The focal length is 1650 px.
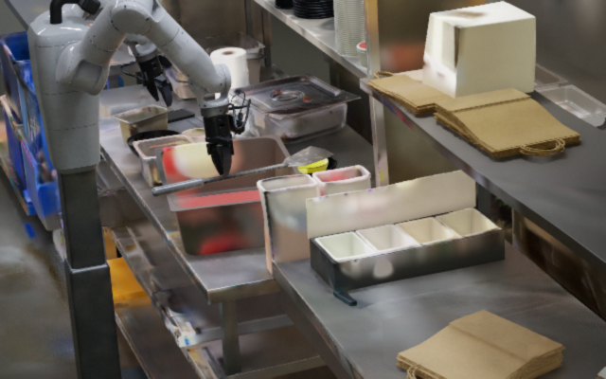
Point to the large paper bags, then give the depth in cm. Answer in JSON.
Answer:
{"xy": [509, 113], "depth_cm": 364.9}

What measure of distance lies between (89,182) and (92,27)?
57.8cm

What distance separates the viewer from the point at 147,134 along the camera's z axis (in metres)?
5.169

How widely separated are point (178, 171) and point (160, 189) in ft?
1.287

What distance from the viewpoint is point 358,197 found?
4.133m

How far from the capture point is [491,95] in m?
3.747

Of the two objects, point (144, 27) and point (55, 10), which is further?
point (55, 10)

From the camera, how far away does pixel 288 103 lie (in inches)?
206.68

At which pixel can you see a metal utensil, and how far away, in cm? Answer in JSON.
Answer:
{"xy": [311, 153], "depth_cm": 460.0}

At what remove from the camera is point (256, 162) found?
4.810m

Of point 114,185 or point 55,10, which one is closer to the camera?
point 55,10

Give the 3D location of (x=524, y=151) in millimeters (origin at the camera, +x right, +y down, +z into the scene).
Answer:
(469, -81, 3500)

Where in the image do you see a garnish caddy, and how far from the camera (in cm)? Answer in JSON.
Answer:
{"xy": [362, 274], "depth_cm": 400.4}

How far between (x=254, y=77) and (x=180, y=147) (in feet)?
3.320

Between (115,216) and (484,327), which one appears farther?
(115,216)

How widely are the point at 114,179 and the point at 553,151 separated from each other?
8.230 feet

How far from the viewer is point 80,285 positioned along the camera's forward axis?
4806 millimetres

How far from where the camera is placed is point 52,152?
4.657 metres

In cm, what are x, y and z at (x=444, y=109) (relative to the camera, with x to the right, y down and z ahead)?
(31.6, -17.9, 368.8)

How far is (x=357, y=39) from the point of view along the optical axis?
14.011 feet
